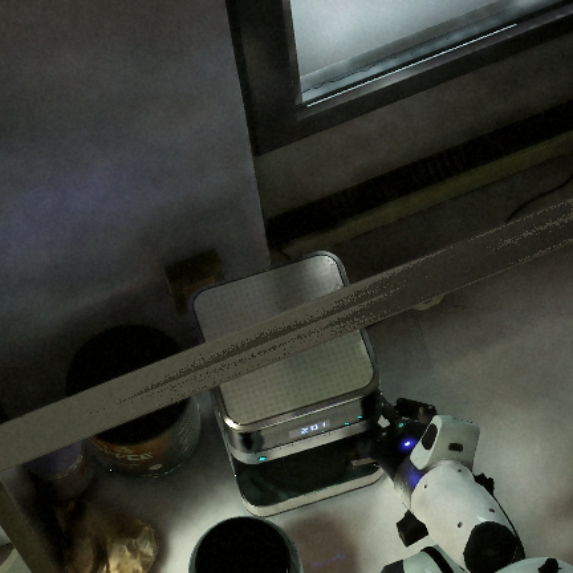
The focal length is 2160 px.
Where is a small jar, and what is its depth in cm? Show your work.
Location: (52, 492)
Endpoints: (38, 494), (95, 467)
Size in pixels = √((95 − 38)² + (494 − 467)²) = 63 px
True size ≈ 8.5 cm
Distance = focal length × true size ÷ size in pixels = 2160 × 8.5 ÷ 63 = 291.4 cm
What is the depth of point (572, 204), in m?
1.16
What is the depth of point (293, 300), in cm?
267.1
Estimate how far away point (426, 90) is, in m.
2.97
